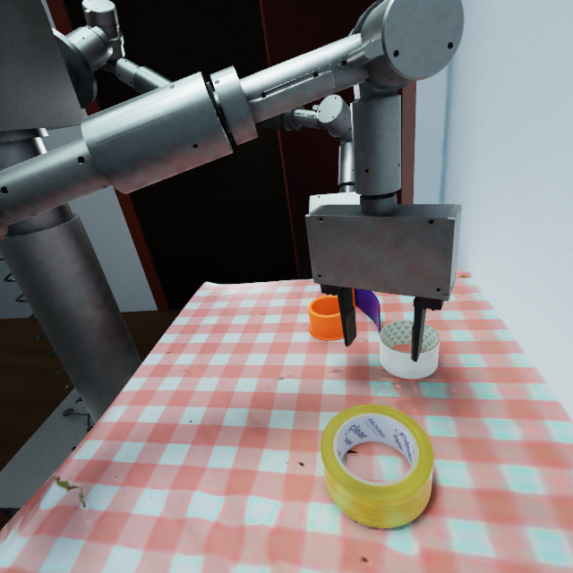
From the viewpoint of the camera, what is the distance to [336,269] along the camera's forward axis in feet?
1.26

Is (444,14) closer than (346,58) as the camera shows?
Yes

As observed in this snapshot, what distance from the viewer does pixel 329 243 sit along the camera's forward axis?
0.37m

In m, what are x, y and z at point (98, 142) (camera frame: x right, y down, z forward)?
(-0.131, -0.100, 0.240)

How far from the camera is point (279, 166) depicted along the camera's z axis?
1642 millimetres

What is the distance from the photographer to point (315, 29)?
977mm

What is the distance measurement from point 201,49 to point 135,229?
0.93 m

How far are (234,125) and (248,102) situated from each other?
0.02m

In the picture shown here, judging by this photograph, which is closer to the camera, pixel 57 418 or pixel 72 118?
pixel 72 118

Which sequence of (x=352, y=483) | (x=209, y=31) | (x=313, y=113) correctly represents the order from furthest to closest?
(x=209, y=31), (x=313, y=113), (x=352, y=483)

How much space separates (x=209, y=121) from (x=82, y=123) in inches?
3.55

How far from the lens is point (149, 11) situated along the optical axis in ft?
4.66

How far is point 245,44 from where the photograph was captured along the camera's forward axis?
143.0cm

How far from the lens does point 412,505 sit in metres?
0.31

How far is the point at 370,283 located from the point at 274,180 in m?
1.41

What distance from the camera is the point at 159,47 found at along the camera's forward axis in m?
1.48

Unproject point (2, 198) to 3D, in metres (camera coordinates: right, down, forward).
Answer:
(-0.213, -0.066, 0.259)
